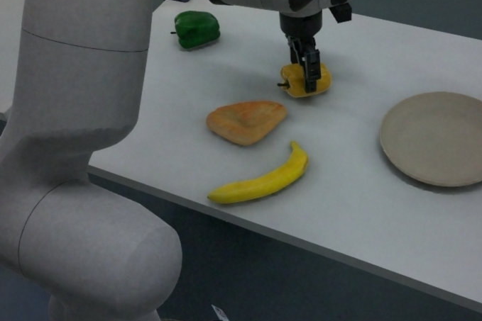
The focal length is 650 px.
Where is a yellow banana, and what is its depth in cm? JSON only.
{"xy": [289, 167], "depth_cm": 107.7}
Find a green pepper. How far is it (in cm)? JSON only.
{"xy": [201, 28], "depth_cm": 133.4}
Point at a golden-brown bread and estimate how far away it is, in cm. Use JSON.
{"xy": [241, 121], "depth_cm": 116.0}
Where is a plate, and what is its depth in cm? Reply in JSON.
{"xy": [460, 127], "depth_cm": 114.6}
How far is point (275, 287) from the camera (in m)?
1.897
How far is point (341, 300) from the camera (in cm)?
185.1
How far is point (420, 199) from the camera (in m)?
1.049
